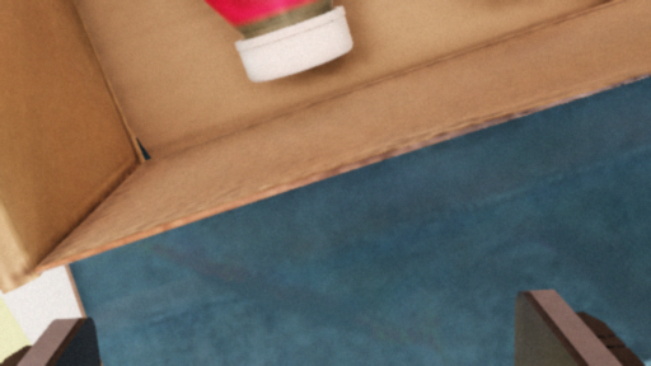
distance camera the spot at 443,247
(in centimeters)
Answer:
32.6
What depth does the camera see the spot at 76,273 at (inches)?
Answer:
12.7
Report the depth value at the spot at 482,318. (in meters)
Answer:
0.336
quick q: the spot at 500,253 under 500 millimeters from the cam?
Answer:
Yes.
